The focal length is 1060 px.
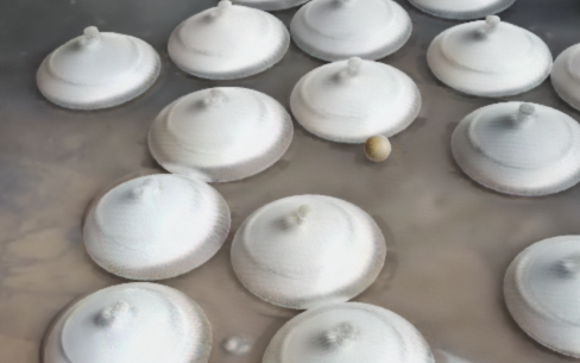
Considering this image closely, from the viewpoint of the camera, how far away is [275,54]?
0.253 metres

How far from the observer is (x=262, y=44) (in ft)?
0.830

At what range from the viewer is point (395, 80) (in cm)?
23.8

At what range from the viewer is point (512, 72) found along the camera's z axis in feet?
0.790

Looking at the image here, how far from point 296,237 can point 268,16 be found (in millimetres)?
83

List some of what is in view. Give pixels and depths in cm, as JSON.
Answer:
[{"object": "white lid", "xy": [222, 139], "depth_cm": 22.4}]

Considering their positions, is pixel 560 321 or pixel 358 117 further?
pixel 358 117

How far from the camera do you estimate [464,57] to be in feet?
0.798

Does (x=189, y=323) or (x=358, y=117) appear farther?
(x=358, y=117)

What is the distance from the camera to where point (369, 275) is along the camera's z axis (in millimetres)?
199

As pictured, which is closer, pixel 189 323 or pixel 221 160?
pixel 189 323

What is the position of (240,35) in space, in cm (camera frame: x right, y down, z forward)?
(-1.2, -3.5, 25.1)

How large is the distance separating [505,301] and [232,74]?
3.52 inches

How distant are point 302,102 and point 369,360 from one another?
0.253ft

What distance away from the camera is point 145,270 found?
20.3 centimetres

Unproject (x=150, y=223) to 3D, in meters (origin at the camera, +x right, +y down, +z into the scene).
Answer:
(-0.027, 0.008, 0.205)

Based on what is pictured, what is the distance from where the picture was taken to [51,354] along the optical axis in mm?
189

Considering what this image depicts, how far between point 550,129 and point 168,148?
0.266 feet
